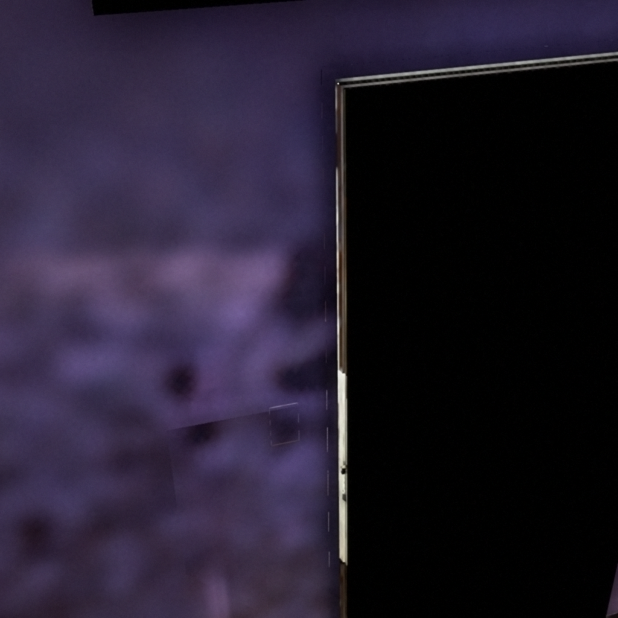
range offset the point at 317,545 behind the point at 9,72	2.7 feet
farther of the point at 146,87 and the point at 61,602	The point at 61,602
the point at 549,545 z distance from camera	8.5 feet
